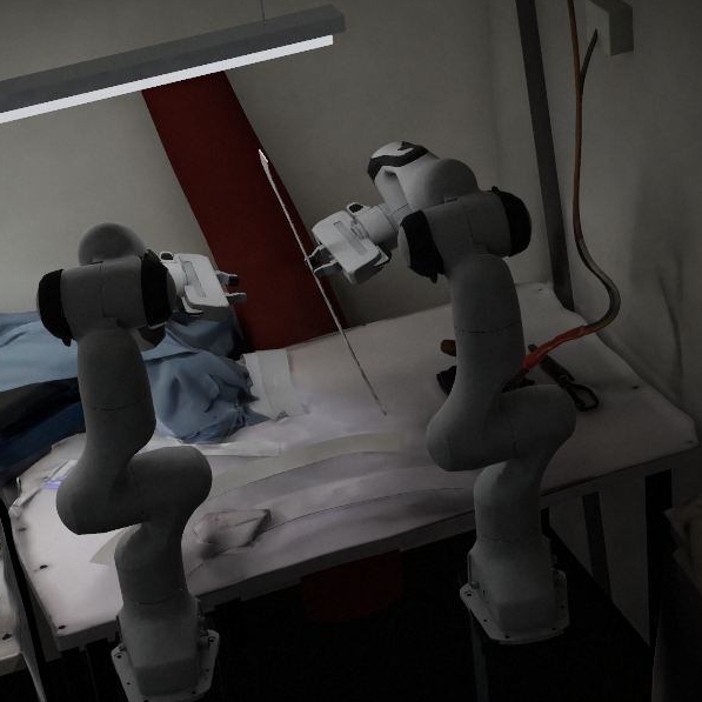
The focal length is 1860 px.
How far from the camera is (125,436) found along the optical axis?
2.90m

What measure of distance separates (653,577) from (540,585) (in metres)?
0.78

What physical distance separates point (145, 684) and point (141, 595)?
0.15 metres

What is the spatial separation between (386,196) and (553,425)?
0.60 m

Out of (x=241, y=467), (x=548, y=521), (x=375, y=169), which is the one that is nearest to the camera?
(x=375, y=169)

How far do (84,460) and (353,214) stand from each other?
32.00 inches

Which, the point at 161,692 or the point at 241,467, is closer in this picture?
the point at 161,692

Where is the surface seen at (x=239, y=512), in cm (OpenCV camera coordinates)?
(-21.2, 30.5, 351.4)

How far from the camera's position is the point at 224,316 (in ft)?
11.06

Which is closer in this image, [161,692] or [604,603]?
[161,692]

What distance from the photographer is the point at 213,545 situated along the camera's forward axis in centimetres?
345.7

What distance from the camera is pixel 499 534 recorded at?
10.213 feet

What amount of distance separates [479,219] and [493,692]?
0.86 meters

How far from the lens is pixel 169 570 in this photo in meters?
3.06

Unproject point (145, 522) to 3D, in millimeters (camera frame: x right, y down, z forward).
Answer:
(-340, 284, 3064)

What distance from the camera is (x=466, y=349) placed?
9.751 ft

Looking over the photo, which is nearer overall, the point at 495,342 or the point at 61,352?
the point at 495,342

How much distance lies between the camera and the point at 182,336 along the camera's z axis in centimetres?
394.9

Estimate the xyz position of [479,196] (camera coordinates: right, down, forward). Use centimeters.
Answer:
(20.8, -25.0, 301.2)

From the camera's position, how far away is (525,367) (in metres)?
3.72

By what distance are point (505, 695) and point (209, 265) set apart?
964 millimetres

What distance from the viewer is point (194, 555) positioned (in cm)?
343.5

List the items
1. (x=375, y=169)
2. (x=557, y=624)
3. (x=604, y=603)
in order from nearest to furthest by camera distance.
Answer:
(x=557, y=624) → (x=375, y=169) → (x=604, y=603)
